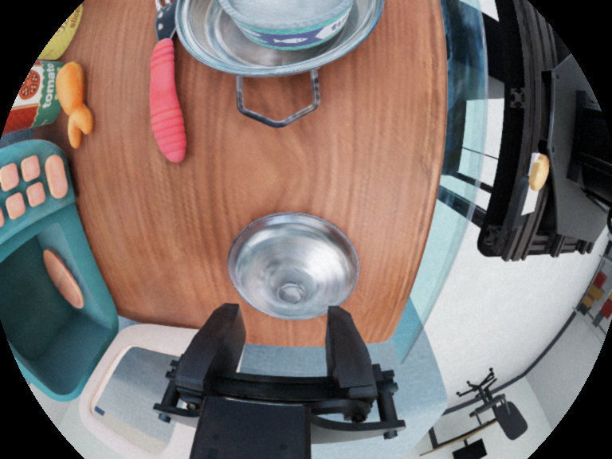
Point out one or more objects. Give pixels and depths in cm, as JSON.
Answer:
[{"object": "pinkish oval disc", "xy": [60, 270], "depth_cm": 12.6}, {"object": "orange toy", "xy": [79, 127], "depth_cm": 9.5}, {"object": "silver pot lid", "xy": [311, 278], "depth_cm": 13.8}, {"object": "red handled fork", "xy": [164, 79], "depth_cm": 8.5}]

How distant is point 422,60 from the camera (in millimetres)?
91

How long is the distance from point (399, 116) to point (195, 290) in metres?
0.197

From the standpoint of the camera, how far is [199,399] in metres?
0.062

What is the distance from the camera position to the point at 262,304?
153 mm

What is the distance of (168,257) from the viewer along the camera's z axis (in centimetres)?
15.1

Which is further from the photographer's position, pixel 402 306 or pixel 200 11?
pixel 402 306

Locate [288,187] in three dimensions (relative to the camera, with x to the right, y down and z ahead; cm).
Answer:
(-1.1, -2.5, 12.8)

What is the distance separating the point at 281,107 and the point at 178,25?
0.075 m

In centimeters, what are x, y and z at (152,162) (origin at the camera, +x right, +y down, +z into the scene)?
(-10.4, -4.6, 11.9)

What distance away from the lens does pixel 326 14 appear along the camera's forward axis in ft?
0.199

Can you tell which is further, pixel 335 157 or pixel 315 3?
pixel 335 157

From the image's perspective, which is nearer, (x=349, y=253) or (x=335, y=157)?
(x=335, y=157)

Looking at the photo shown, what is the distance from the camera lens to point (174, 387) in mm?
65

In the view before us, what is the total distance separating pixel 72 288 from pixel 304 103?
0.289 meters

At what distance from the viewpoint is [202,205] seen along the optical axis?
13.3 centimetres

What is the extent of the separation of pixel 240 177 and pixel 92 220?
16.5 centimetres

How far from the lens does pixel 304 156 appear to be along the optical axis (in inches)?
4.74
